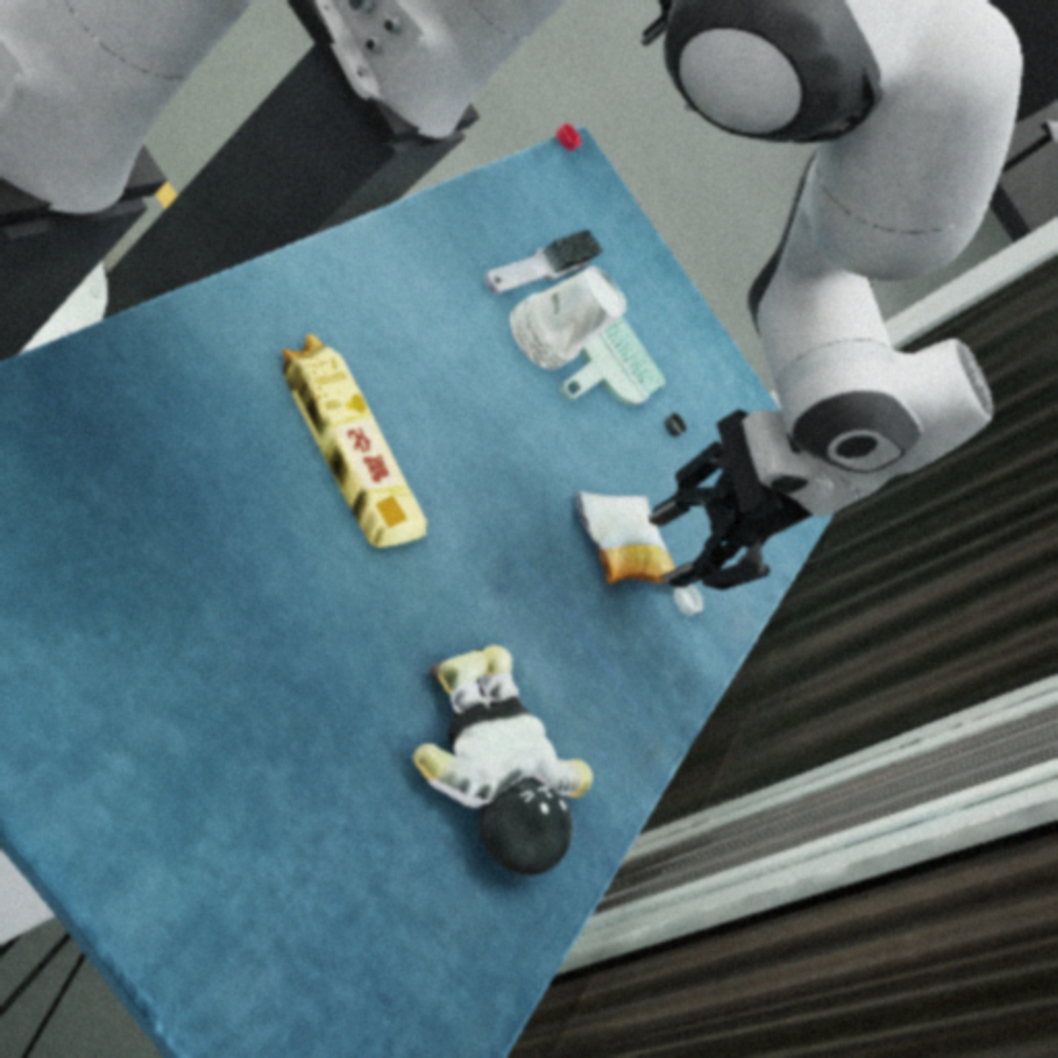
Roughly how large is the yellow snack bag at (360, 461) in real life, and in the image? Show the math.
Real size ≈ 18.4 cm
Endpoints: (303, 349), (403, 543)
Apparent size = √((403 - 303)² + (543 - 349)²) = 218 px
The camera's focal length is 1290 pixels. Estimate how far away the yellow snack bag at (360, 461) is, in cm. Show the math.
Depth = focal length × real size / apparent size = 1290 × 18.4 / 218 = 108.9 cm
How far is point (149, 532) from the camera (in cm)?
89.6
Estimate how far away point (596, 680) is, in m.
1.174
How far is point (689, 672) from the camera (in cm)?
128.5
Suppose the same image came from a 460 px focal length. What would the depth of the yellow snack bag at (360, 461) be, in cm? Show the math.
Depth = focal length × real size / apparent size = 460 × 18.4 / 218 = 38.8 cm
